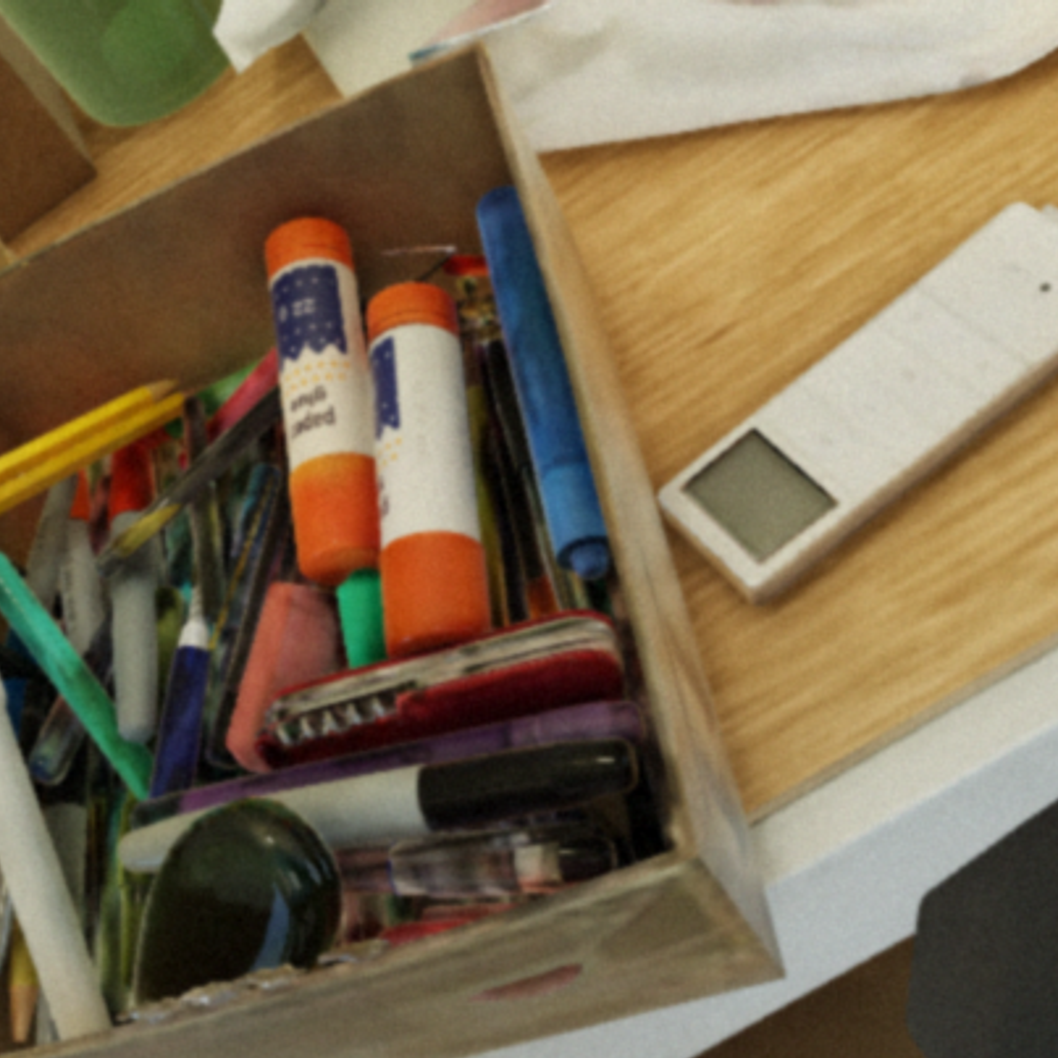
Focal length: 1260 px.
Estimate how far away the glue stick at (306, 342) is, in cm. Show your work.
Real span ≈ 2.5 cm
Endpoints: (275, 346), (364, 336)
Span in the image = √((364 − 275)² + (346 − 336)²) = 90 px
Distance = focal length × real span ÷ span in the image = 1260 × 2.5 ÷ 90 = 35.0 cm
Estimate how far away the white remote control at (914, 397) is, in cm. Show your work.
Real span ≈ 4.5 cm
Endpoints: (858, 328), (958, 452)
Span in the image = √((958 − 858)² + (452 − 328)²) = 159 px
Distance = focal length × real span ÷ span in the image = 1260 × 4.5 ÷ 159 = 35.7 cm
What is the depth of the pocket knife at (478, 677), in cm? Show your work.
Real span ≈ 9.0 cm
Endpoints: (265, 721), (622, 649)
Span in the image = √((622 − 265)² + (721 − 649)²) = 364 px
Distance = focal length × real span ÷ span in the image = 1260 × 9.0 ÷ 364 = 31.2 cm
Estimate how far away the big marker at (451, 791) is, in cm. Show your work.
Real span ≈ 1.5 cm
Endpoints: (446, 761), (459, 829)
Span in the image = √((459 − 446)² + (829 − 761)²) = 69 px
Distance = focal length × real span ÷ span in the image = 1260 × 1.5 ÷ 69 = 27.4 cm
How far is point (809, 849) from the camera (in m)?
0.322
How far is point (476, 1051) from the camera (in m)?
0.322
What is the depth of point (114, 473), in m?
0.402
